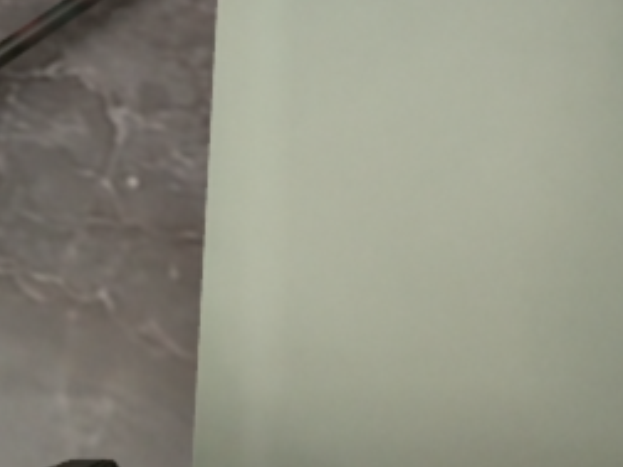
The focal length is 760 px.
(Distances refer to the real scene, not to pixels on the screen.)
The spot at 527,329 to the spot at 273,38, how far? 4.7cm or so.
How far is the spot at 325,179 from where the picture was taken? Estimated at 9.2cm.
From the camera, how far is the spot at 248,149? Looks like 9.6cm.
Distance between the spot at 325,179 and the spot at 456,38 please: Looks like 2.4cm.
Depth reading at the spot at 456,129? The spot at 456,129 sits about 9.0cm away.
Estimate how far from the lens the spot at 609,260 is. The camera is 8.2cm from the spot at 609,260.
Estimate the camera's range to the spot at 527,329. That's 8.3cm.
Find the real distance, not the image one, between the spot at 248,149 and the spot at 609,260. Just about 4.5cm.
